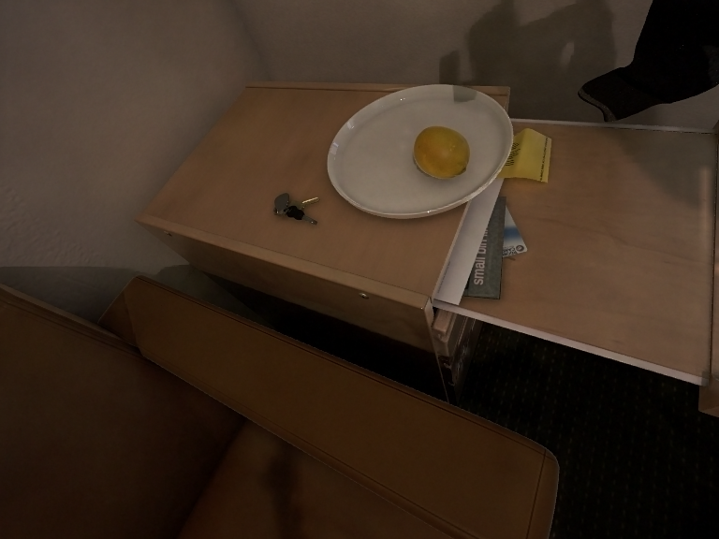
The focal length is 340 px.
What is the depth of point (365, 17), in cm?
63.3
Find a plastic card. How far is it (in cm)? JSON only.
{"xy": [511, 240], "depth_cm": 43.7}
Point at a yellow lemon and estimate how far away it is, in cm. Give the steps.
Position in the image: (443, 152)
Edge pixels: (413, 152), (469, 152)
Size in the image = 469 - 413 = 56 px
Actual size ≈ 6.9 cm
Distance from the camera = focal length * actual size / size in the image = 340 * 6.9 / 56 = 41.9 cm
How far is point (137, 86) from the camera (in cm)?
60.2
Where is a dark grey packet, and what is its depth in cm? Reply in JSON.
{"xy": [481, 285], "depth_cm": 41.4}
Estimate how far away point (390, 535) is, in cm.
50.8
